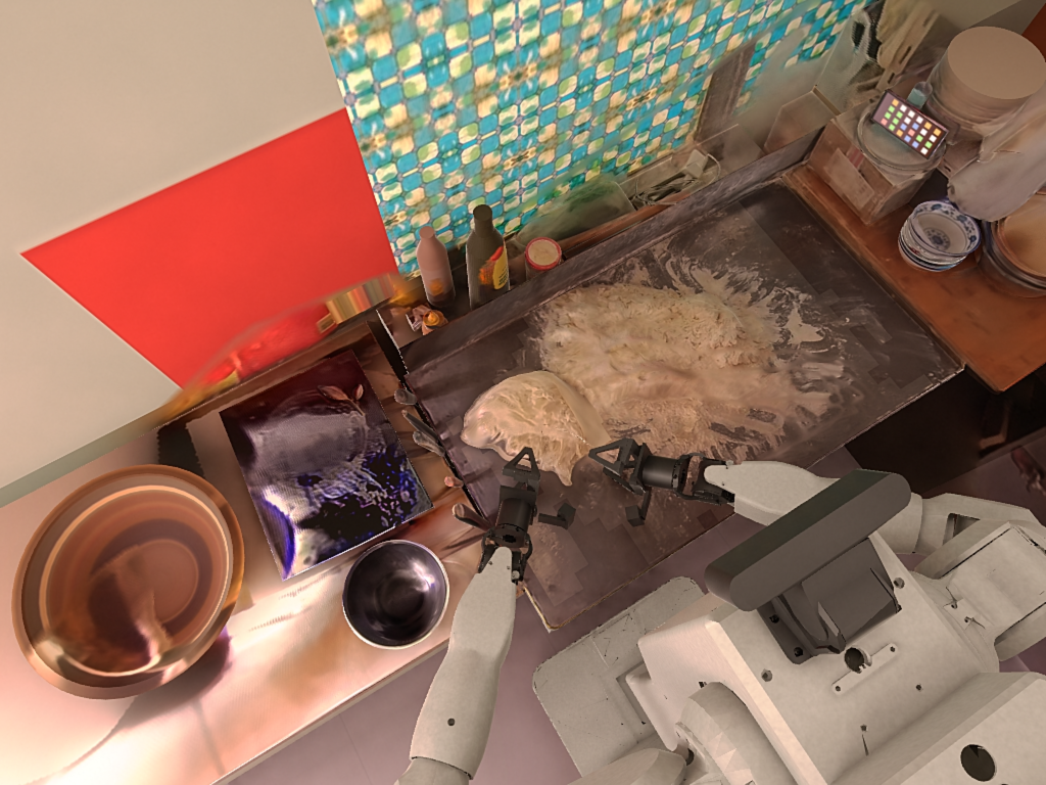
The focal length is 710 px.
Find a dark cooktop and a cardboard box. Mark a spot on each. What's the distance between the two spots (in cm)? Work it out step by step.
Dark cooktop: at (326, 450), depth ≈ 138.1 cm
Cardboard box: at (827, 160), depth ≈ 159.1 cm
Gap across the image ≈ 123.3 cm
Depth gap = 159.1 - 138.1 = 21.0 cm
Total distance = sqrt(gap across the image^2 + depth gap^2) = sqrt(123.3^2 + 21.0^2) = 125.1 cm
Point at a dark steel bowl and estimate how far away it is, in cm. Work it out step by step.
Pixel: (386, 580)
Edges: (395, 539), (395, 649)
Size in the image = 649 - 539 = 110 px
Actual size ≈ 18.8 cm
Depth = focal length * actual size / size in the image = 710 * 18.8 / 110 = 121.3 cm
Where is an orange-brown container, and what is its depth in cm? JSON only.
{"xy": [94, 635], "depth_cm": 126.8}
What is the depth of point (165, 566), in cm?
134.5
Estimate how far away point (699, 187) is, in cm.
151.5
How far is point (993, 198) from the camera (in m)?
1.435
